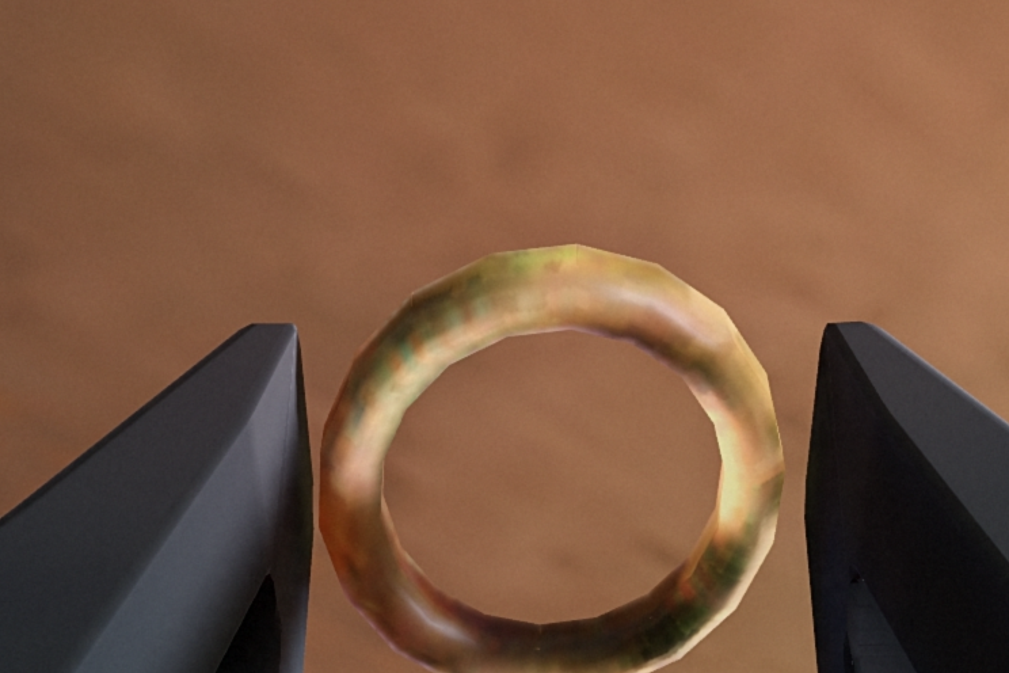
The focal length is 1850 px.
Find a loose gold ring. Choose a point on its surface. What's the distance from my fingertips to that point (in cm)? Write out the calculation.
Where the fingertips would meet: at (559, 413), depth ≈ 10.7 cm
Loose gold ring: at (437, 316), depth ≈ 9.8 cm
Forward = object depth - fingertip depth = 9.8 - 10.7 = -0.9 cm
Right of the fingertips ≈ -0.7 cm
Down from the fingertips ≈ -0.6 cm
Distance = √(forward² + right² + down²) = √((-0.9)² + (-0.7)² + (-0.6)²) = 1.3 cm
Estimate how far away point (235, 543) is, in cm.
8.3
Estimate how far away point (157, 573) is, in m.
0.070
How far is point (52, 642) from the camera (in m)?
0.061
